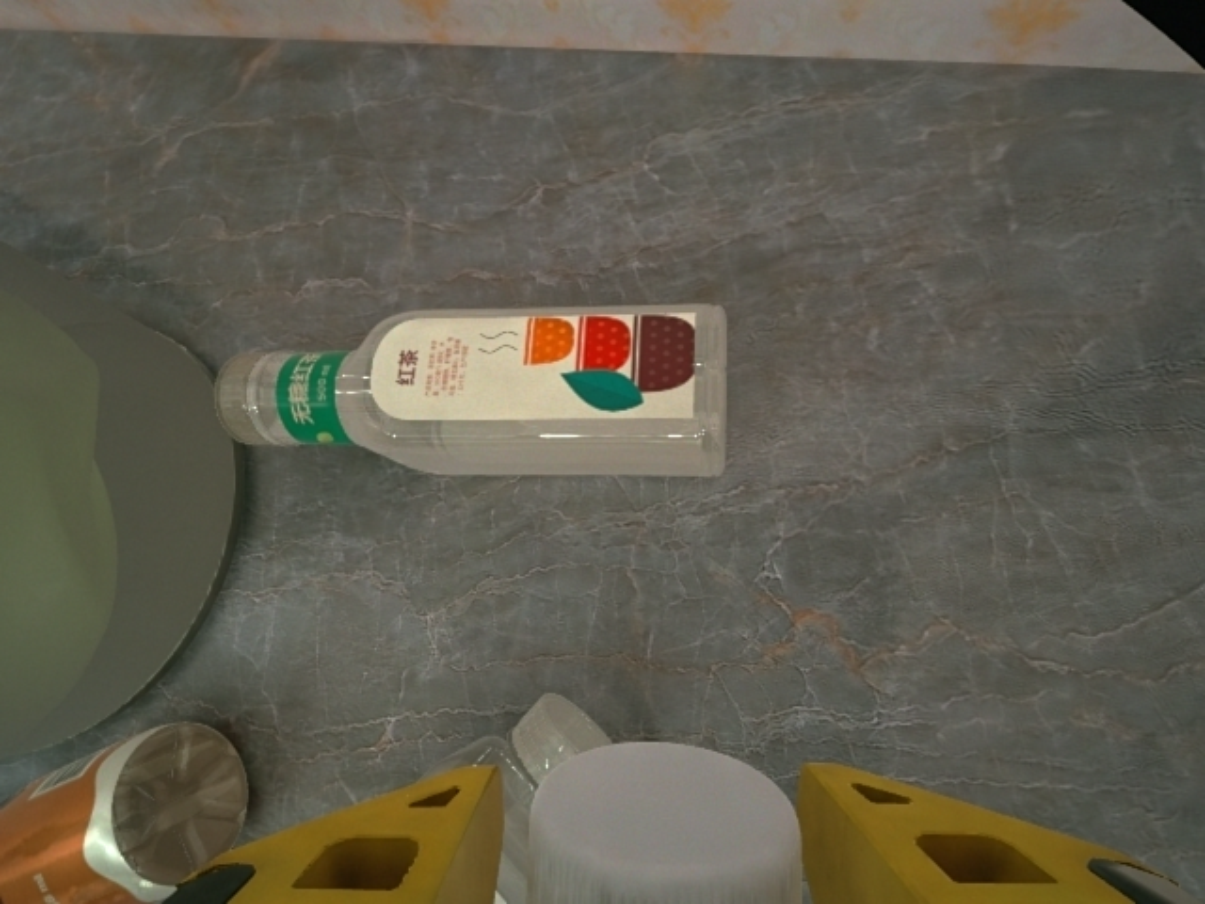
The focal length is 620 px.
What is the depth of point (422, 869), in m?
0.064
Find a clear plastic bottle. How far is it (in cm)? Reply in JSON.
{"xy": [663, 370], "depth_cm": 20.9}
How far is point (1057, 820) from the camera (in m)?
0.210
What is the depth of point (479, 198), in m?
0.313
